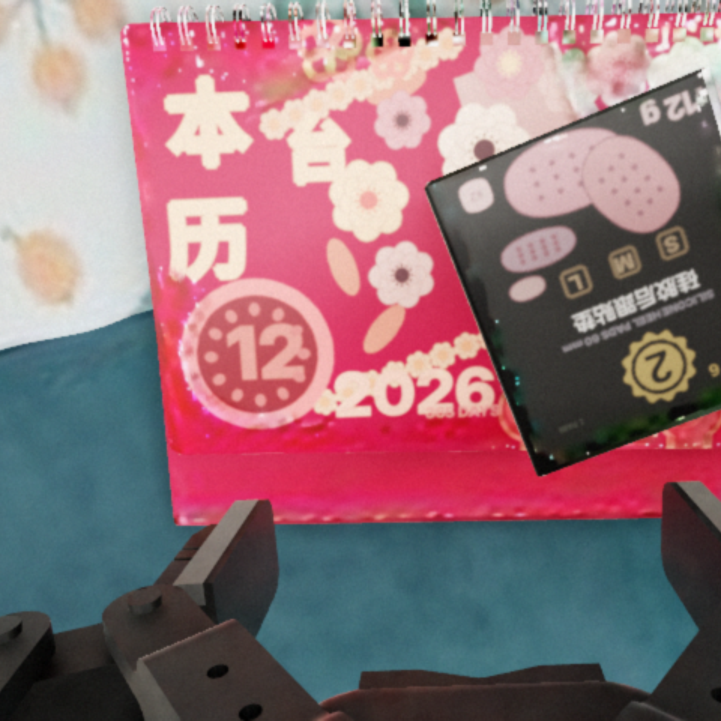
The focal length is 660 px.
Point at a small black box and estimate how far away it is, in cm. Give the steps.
Position in the image: (607, 253)
Edge pixels: (565, 124), (682, 423)
Size in pixels = √((682 − 565)² + (423 − 124)²) = 321 px
Real size ≈ 8.4 cm
Distance from the camera = focal length × real size ÷ size in pixels = 660 × 8.4 ÷ 321 = 17.3 cm
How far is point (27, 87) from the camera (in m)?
0.223
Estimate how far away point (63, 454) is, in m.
0.251
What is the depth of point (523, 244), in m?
0.170
